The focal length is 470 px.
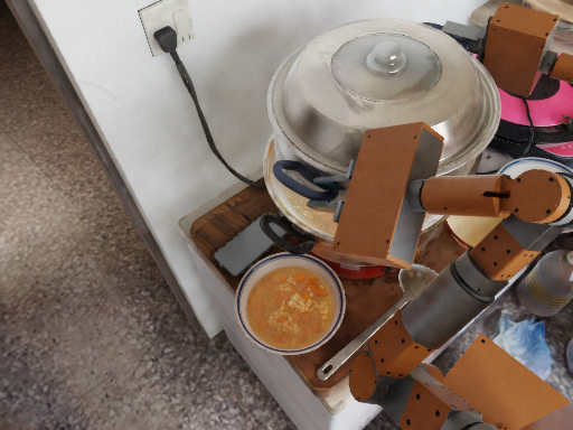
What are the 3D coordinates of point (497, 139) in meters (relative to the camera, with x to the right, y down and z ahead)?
(0.506, -0.181, 1.119)

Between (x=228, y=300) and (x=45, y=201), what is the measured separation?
1471 millimetres

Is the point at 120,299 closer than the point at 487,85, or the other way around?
the point at 487,85

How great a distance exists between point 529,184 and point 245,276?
57.1cm

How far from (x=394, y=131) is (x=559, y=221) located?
0.20 m

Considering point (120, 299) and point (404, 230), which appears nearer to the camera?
point (404, 230)

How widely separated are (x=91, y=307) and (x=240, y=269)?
1.18 metres

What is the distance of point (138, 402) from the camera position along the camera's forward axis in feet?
5.43

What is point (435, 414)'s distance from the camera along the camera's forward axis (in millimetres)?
506

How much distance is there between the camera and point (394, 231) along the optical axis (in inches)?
19.28

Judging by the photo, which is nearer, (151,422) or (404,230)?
(404,230)

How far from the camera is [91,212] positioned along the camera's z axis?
214.0cm

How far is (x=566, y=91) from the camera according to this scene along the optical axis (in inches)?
43.46

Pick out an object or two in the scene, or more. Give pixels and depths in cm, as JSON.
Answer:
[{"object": "covered steel steamer pot", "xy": [296, 165], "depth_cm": 69.2}, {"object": "black power cord", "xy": [234, 173], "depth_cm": 103.8}]

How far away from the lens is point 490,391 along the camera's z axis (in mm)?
1380

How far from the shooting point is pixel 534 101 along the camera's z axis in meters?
1.09

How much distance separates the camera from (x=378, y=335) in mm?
563

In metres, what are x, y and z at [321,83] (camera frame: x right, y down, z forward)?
(0.051, -0.191, 0.677)
